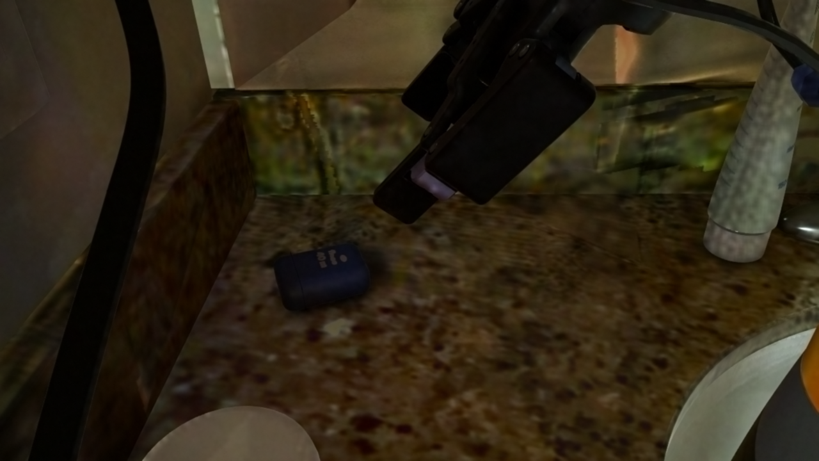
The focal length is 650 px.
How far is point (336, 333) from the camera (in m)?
0.354
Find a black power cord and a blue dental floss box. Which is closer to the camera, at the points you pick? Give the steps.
Black power cord: at (75, 353), depth ~ 12.9 cm
Blue dental floss box: at (313, 273), depth ~ 37.2 cm
Compare the depths: 12.9 < 37.2
Closer: black power cord
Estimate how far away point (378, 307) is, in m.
0.371
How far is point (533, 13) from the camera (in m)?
0.229
